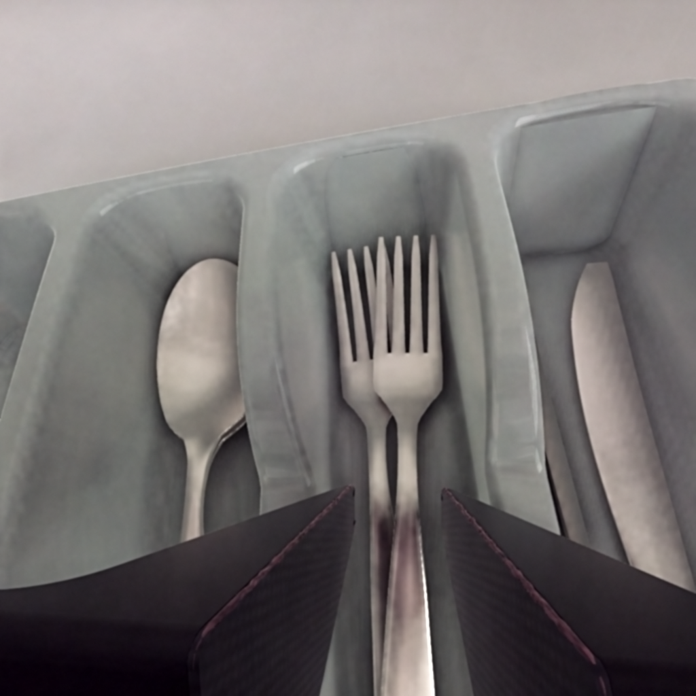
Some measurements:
- What's the depth of the silver knife at (621, 412) in this frame?
- Roughly 5.2 in.
- hey which is further back, the spot at pixel (636, 300) or the silver fork at (407, 585)
- The spot at pixel (636, 300).
- Which object has the greater depth, the spot at pixel (500, 523) or the spot at pixel (35, 195)?
- The spot at pixel (35, 195).
- Is the spot at pixel (266, 168) farther from the camera than the spot at pixel (51, 39), or is it the other way around?
- The spot at pixel (51, 39).
- The spot at pixel (452, 73) and the spot at pixel (340, 259): which is further from the camera?
- The spot at pixel (452, 73).
